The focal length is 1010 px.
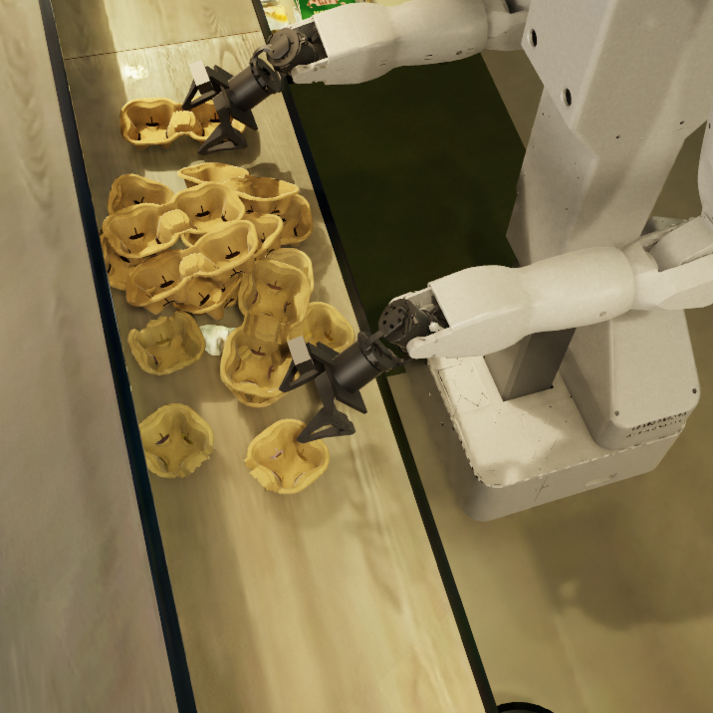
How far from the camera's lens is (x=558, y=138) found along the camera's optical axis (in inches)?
62.97

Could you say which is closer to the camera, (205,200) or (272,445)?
(272,445)

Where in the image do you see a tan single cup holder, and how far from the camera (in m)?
(169, 419), 1.518 m

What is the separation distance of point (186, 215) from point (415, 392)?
96.0 cm

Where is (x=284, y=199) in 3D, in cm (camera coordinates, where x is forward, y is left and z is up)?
(166.8, 11.8, 25.5)

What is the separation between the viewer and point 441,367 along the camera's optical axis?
7.349ft

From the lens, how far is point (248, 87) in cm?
163.7

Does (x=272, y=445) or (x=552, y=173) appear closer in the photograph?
(x=272, y=445)

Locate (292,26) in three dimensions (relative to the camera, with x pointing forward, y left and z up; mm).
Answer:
(1631, 102, 523)

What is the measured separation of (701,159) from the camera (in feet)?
4.35

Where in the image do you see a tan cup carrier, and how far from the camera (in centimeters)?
[266, 334], 153.8 centimeters

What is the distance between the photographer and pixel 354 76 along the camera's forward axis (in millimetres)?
1652

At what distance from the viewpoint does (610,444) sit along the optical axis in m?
2.13

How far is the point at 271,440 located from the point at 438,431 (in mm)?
869

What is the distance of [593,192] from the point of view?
5.149 ft

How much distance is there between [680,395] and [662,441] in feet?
0.46

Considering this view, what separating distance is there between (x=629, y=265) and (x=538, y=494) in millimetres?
920

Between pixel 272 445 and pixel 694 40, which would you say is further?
pixel 272 445

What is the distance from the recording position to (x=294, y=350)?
1346 millimetres
